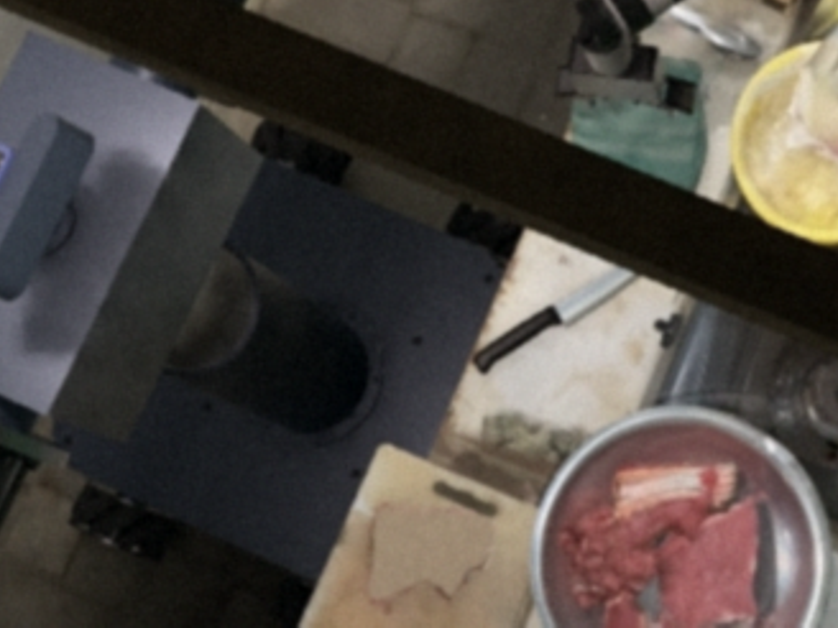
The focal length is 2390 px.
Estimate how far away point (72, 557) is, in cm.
336.2
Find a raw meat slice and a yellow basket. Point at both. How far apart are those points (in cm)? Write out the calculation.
Raw meat slice: at (685, 575), depth ≈ 253.3 cm
Yellow basket: at (742, 118), depth ≈ 258.3 cm
Difference across the image ≈ 48.8 cm
Depth difference = 258.3 − 253.3 = 5.0 cm
Total distance = √(difference across the image² + depth difference²) = √(48.8² + 5.0²) = 49.1 cm
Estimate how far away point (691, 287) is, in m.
1.163
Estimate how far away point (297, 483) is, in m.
3.095
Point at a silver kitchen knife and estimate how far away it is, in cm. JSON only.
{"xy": [578, 310], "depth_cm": 275.5}
